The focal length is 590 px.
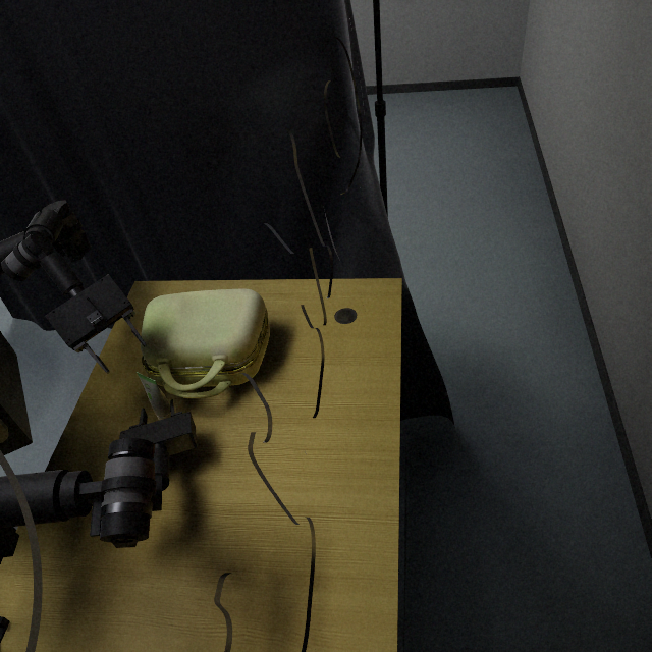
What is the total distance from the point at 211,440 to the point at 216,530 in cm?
22.1

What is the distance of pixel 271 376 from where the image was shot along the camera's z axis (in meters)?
1.467

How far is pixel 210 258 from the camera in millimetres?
2291

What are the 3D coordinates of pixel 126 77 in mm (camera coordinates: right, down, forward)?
(-590, -735, 1740)

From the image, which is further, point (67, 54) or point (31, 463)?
point (31, 463)

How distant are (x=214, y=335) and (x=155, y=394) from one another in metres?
0.188

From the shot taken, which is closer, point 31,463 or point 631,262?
point 631,262

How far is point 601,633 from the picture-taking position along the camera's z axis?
166.3cm

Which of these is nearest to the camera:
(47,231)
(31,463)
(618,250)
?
(47,231)

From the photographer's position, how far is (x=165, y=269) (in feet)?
7.778

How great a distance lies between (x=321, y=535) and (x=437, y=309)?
1.618 meters

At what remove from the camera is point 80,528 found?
1.232m

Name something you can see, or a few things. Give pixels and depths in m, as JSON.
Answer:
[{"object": "pale yellow toiletry case", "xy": [205, 327], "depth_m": 1.391}]

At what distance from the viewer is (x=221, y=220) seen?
2.125 meters

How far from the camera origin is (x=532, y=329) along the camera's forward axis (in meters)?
2.481

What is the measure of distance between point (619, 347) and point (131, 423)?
166.0cm

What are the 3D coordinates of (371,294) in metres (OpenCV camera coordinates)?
(0.126, -0.087, 1.636)

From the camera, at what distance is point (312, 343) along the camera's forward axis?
1530mm
